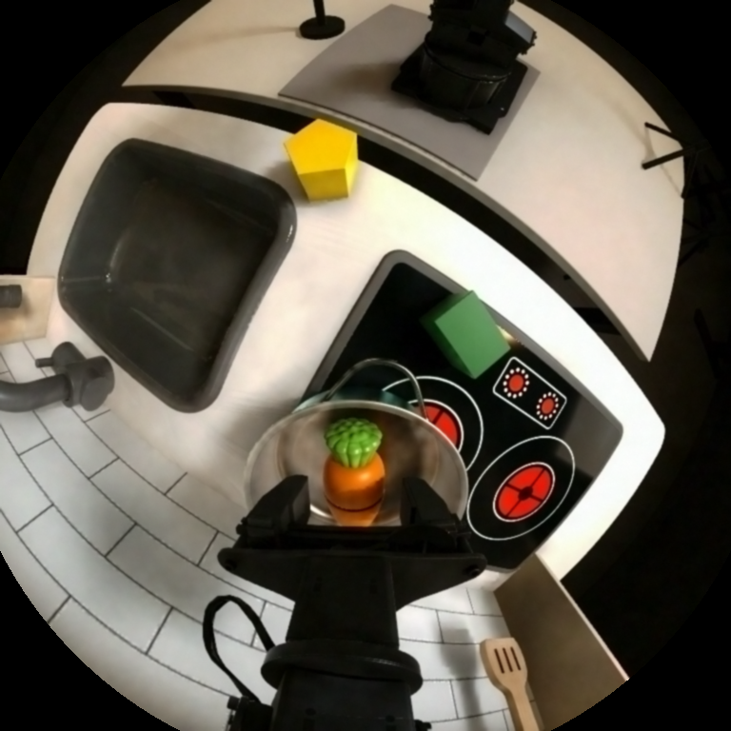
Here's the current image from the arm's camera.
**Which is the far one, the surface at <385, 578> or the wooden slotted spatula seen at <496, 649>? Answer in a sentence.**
Looking at the surface at <385, 578> and the wooden slotted spatula seen at <496, 649>, the one further back is the wooden slotted spatula seen at <496, 649>.

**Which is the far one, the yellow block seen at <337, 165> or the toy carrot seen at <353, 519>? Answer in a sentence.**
Looking at the yellow block seen at <337, 165> and the toy carrot seen at <353, 519>, the one further back is the toy carrot.

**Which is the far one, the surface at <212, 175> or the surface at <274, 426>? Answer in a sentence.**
Looking at the surface at <212, 175> and the surface at <274, 426>, the one further back is the surface at <212, 175>.

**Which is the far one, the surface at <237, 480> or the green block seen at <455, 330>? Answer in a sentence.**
Looking at the surface at <237, 480> and the green block seen at <455, 330>, the one further back is the surface at <237, 480>.

